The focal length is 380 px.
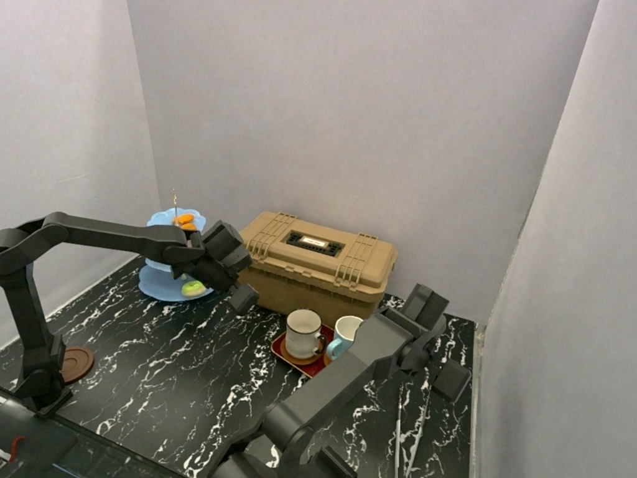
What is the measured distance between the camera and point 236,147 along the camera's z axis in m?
1.194

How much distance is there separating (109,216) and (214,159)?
1.263 ft

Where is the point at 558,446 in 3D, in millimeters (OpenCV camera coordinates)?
(268, 232, 426)

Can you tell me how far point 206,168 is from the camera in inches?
49.94

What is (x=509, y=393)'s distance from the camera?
0.648 meters

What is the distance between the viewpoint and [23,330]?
2.270ft

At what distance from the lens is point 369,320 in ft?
1.720

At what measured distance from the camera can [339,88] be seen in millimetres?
1010

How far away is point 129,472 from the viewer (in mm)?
721

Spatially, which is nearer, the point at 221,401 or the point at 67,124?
the point at 221,401

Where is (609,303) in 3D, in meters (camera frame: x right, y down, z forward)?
(0.282, 0.062, 0.369)

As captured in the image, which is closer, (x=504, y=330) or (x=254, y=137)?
(x=504, y=330)

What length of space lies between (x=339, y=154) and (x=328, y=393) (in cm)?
78.1

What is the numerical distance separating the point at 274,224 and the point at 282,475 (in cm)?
78.8

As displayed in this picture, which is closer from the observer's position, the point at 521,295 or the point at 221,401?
the point at 521,295

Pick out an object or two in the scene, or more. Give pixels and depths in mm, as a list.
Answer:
- white mug (306, 339): 921 mm

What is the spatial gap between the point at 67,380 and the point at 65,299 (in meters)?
0.376

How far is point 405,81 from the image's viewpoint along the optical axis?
3.126 feet
